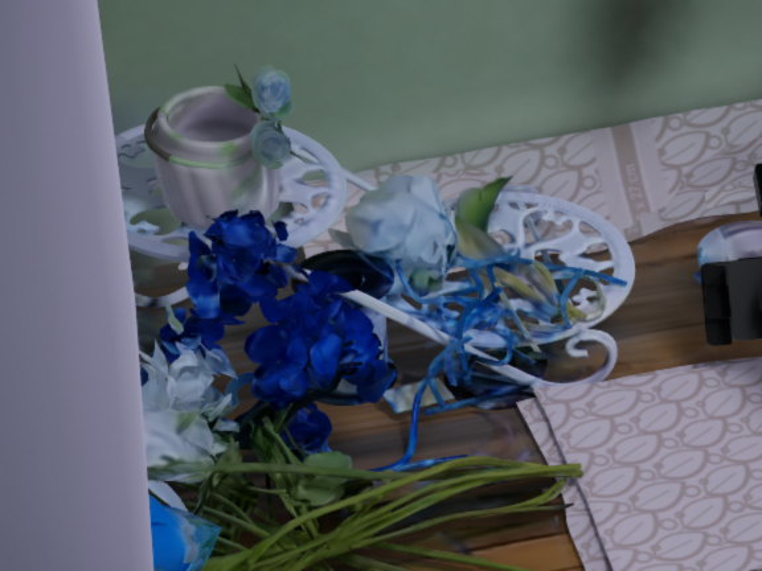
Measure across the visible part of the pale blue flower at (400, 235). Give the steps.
Physical size ≈ 13.5 cm
Edge pixels: (330, 236), (487, 234)
Size in pixels = sqrt((487 - 330)^2 + (236 - 234)^2) = 157 px
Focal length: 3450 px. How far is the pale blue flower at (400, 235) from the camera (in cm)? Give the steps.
Depth = focal length * physical size / size in pixels = 3450 * 13.5 / 157 = 296.7 cm
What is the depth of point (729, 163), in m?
3.047
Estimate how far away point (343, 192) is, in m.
2.776
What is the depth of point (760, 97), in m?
3.092
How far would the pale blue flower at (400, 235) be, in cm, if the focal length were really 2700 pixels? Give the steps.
Depth = focal length * physical size / size in pixels = 2700 * 13.5 / 157 = 232.2 cm
